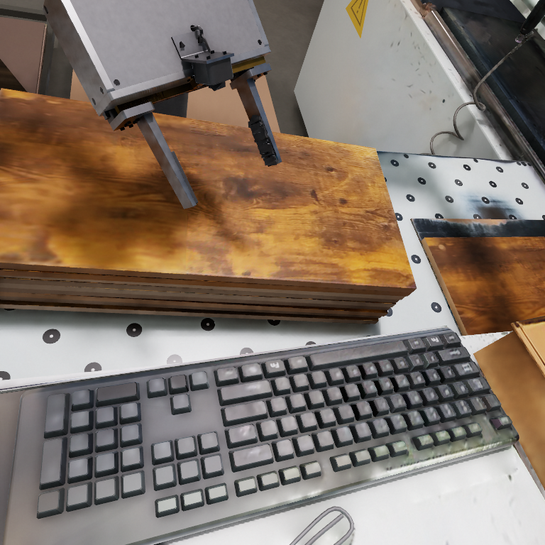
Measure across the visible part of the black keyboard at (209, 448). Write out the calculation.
Actual size ≈ 43.9 cm
Edge pixels: (9, 479), (500, 405)
Apparent size = √((500 − 9)² + (479 − 405)²) = 497 px
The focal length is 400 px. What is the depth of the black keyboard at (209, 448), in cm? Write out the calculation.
Distance from the camera = focal length × actual size / apparent size = 400 × 43.9 / 497 = 35.3 cm
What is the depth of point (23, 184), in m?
0.465
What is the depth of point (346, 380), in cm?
39.8
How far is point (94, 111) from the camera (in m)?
0.553
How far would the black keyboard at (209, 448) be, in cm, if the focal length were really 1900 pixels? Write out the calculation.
Distance from the camera = focal length × actual size / apparent size = 1900 × 43.9 / 497 = 167.8 cm
